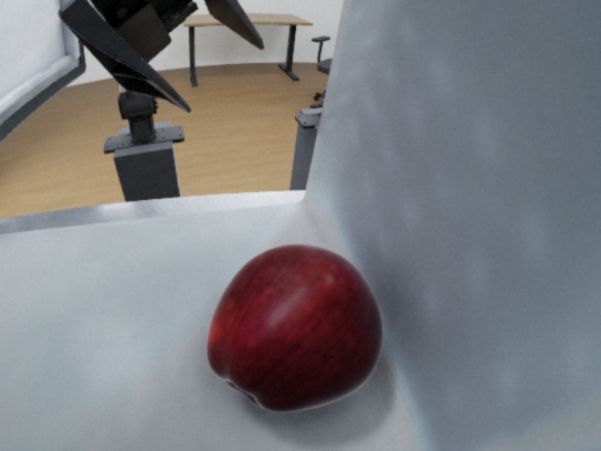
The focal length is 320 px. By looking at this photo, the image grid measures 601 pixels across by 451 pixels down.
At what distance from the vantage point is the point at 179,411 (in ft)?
0.403

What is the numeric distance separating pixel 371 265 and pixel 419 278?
0.037 m

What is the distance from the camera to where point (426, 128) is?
0.107 metres

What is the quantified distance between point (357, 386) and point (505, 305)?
6.3 centimetres

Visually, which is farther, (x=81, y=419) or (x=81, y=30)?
(x=81, y=30)

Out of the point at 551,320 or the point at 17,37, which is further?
the point at 17,37

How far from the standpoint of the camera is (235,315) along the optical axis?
0.111m

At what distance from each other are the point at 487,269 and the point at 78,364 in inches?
7.35

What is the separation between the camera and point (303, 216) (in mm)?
232

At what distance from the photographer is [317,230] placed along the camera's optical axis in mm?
218

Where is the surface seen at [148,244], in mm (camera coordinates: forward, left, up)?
(190, 99, -13)

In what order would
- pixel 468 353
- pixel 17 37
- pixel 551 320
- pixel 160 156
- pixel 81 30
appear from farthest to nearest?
1. pixel 160 156
2. pixel 17 37
3. pixel 81 30
4. pixel 468 353
5. pixel 551 320

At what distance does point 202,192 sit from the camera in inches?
73.93

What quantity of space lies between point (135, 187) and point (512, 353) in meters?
0.765

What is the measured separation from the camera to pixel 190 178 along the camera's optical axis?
1.962m

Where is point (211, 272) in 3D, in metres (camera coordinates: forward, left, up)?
(0.184, 0.053, -0.029)

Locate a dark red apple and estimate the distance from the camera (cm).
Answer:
(314, 342), 10.1 cm

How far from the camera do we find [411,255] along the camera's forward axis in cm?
12.6
